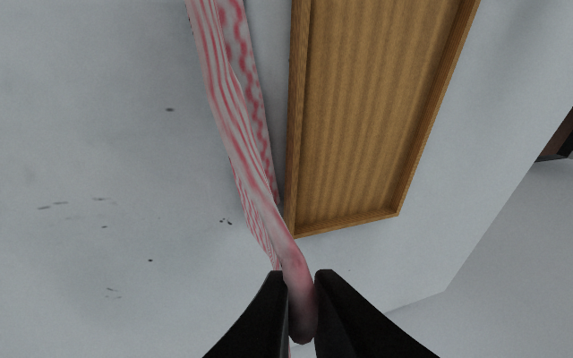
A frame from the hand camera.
Under 1000 millimeters from the camera, the surface at x=476, y=240? Return a boolean. true
Under 100 millimeters from the camera, the wooden tray seen at x=427, y=122? Return a boolean. false
Under 200 millimeters from the camera, the surface at x=22, y=350? Return a boolean. false
Under 80 millimeters from the camera, the surface at x=120, y=52? Return a boolean. false
Under 400 millimeters from the camera, the surface at x=169, y=235? Return a boolean. true
